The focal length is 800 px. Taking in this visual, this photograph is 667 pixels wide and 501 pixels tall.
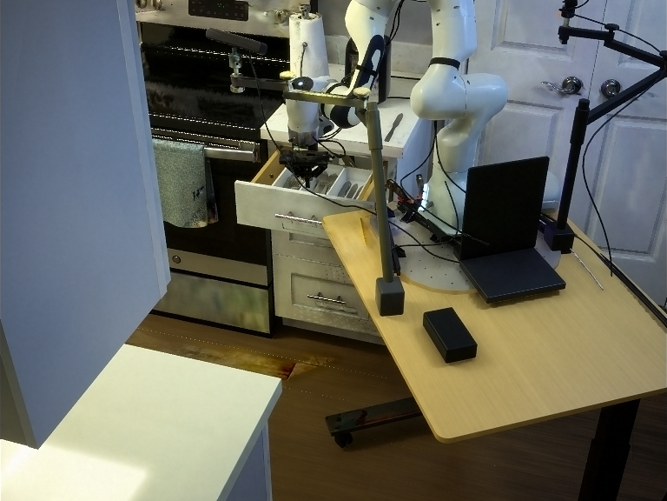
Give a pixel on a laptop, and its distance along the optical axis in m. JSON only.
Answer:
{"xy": [513, 210], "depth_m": 2.025}

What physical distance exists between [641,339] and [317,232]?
102.3cm

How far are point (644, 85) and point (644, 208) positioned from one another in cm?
105.5

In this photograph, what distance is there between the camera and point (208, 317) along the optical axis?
320.1 centimetres

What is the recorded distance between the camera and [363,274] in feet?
6.819

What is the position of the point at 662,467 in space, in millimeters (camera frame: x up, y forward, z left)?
(-714, 2636, -1083)

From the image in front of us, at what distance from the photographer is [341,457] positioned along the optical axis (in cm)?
266.7

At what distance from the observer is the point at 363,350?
3.112 m

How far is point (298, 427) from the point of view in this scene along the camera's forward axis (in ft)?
9.111

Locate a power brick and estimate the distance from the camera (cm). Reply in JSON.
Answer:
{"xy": [453, 330], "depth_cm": 182.0}

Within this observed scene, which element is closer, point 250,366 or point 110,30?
point 110,30

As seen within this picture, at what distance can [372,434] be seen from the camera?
2.752m

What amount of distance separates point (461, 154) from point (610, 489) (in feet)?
3.031

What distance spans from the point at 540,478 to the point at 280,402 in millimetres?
927

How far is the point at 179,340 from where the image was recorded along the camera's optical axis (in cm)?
316.0

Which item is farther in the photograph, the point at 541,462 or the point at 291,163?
the point at 541,462

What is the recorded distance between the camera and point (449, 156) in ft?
6.949

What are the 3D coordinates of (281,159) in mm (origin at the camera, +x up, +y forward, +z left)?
(249, 2195, 142)

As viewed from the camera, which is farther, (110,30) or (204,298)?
(204,298)
